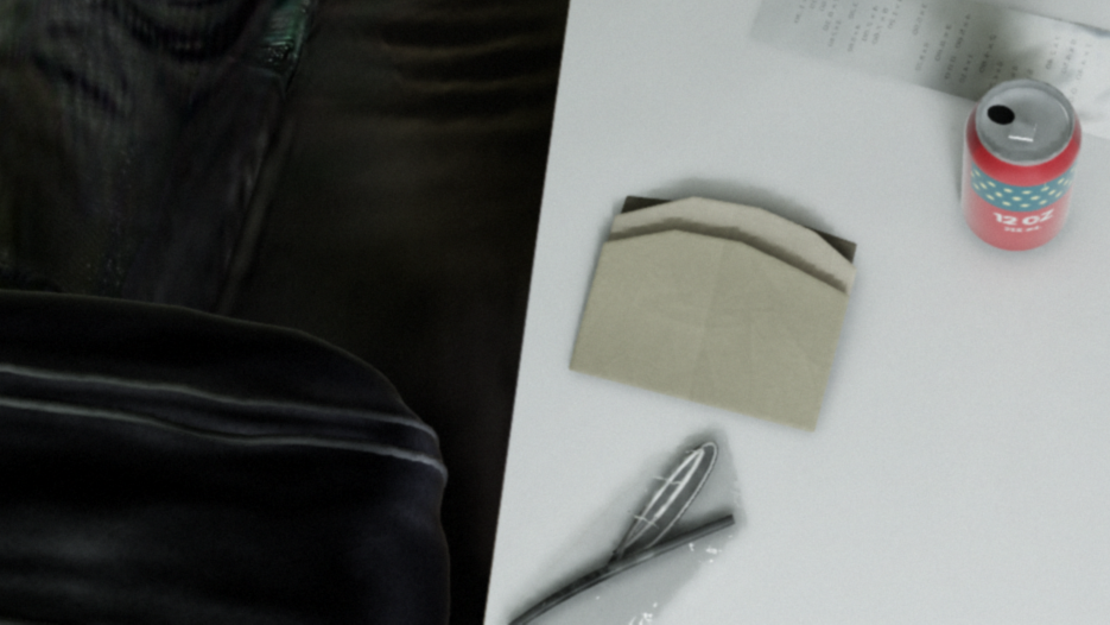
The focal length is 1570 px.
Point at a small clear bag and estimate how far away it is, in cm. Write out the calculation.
Position in the image: (644, 541)
Edge pixels: (599, 515), (678, 595)
Size in the image = √((678 − 599)² + (595 − 515)²) = 112 px
Real size ≈ 6.8 cm
Distance from the camera = focal length × real size / size in the image = 1570 × 6.8 / 112 = 95.3 cm
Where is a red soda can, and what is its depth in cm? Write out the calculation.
Position in the image: (1031, 191)
Edge pixels: (962, 161), (1076, 167)
Size in the image = √((1076 − 962)² + (167 − 161)²) = 114 px
Real size ≈ 6.4 cm
Distance from the camera = focal length × real size / size in the image = 1570 × 6.4 / 114 = 88.1 cm
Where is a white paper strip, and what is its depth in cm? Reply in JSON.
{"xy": [828, 6], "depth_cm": 110.2}
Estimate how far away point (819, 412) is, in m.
0.974
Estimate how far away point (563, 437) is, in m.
1.001
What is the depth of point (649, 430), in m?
0.992
